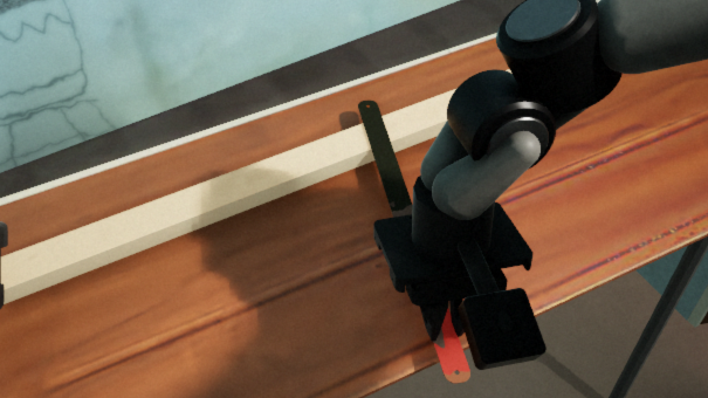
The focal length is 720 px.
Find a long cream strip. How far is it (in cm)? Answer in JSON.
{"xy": [180, 212], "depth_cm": 66.5}
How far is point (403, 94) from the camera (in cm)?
79.5
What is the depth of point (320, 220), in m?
0.684
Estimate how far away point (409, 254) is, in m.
0.519
